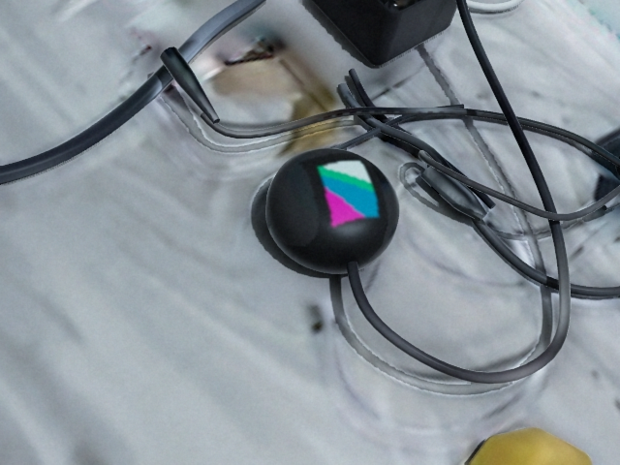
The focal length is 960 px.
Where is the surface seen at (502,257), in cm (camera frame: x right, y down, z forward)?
(8.4, 1.1, 42.0)

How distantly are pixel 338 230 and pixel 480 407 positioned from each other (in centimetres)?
9.0

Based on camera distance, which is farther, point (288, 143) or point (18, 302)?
point (288, 143)

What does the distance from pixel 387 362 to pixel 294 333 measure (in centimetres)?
3.9

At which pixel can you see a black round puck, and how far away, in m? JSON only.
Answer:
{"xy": [319, 232], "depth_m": 0.378}

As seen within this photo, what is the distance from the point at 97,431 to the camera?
34.5cm

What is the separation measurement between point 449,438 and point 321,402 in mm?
51

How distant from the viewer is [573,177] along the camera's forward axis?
1.482 ft

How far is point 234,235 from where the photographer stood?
399 millimetres

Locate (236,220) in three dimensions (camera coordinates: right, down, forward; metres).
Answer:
(-0.031, -0.005, 0.403)

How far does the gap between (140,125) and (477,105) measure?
0.531 feet

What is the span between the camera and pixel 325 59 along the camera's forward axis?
0.460m

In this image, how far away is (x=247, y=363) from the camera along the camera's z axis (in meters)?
0.370

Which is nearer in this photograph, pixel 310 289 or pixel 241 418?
pixel 241 418

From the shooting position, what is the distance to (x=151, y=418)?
1.152 feet

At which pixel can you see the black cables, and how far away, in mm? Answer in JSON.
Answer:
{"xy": [449, 181], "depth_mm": 424}

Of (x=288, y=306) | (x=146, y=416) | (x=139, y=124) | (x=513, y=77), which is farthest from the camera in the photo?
(x=513, y=77)

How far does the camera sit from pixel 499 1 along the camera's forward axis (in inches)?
19.92

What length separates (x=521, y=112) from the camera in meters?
0.467
